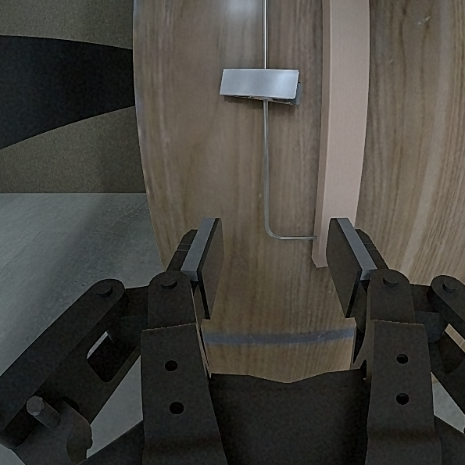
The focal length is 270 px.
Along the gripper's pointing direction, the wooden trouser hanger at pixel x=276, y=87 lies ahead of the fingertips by 5.7 cm.
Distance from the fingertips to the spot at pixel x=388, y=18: 16.0 cm.
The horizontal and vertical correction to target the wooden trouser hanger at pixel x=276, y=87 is 0.1 cm right and 6.0 cm up.
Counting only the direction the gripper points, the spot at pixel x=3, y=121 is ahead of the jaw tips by 12.8 cm.
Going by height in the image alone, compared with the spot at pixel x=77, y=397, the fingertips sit higher.
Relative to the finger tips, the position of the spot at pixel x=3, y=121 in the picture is higher.
